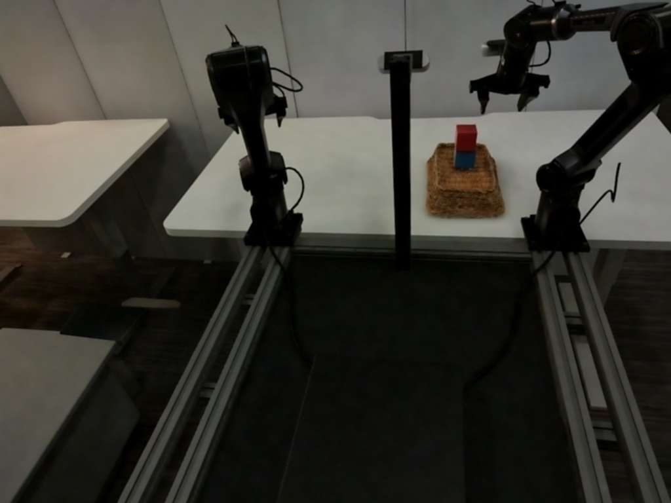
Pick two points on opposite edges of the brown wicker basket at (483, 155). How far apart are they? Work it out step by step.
Real span: about 18.5 cm
Opposite edges: (426, 180), (497, 180)
Span in the image = 497 - 426 = 71 px
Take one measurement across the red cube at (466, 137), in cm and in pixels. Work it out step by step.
Real span: about 6.6 cm
Opposite edges: (466, 124), (466, 150)
Span in the image = 150 - 124 = 26 px
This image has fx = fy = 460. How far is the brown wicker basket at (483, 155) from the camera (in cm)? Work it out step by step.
Distance from the camera = focal length * real span / span in the image = 460 * 18.5 / 71 = 119.9 cm
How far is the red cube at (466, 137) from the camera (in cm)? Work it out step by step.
Distance from the camera = focal length * real span / span in the image = 460 * 6.6 / 26 = 116.8 cm
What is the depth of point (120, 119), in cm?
188.9
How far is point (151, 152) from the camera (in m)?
1.966
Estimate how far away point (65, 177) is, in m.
1.532
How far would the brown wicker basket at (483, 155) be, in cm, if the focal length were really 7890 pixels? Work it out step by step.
Distance from the camera = focal length * real span / span in the image = 7890 * 18.5 / 71 = 2055.8 cm
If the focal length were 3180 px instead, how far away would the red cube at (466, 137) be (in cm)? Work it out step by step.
Distance from the camera = focal length * real span / span in the image = 3180 * 6.6 / 26 = 807.2 cm
